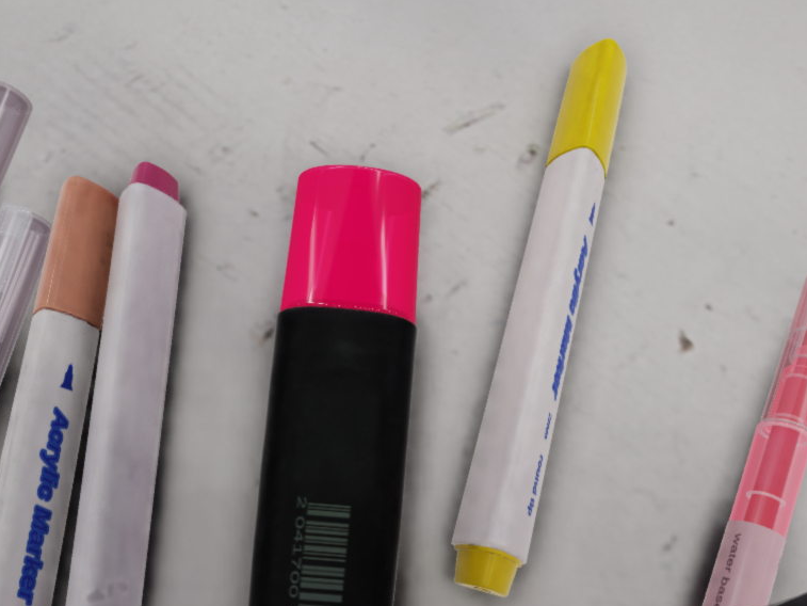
I'm wondering whether the pink highlighter cap near (376, 268) is less wide than 1.5 centimeters. True or false?

False.

Report the depth value at the white pen near (142, 242). Report lengths in cm. Reply in plain English.

The estimated depth of the white pen near (142, 242) from the camera is 14.7 centimeters.

Estimate how far the pink highlighter cap near (376, 268) lies from the white pen near (142, 242) in the physical scene. Report lengths in cm. Reply in plain English.

The white pen near (142, 242) and the pink highlighter cap near (376, 268) are 4.8 centimeters apart.

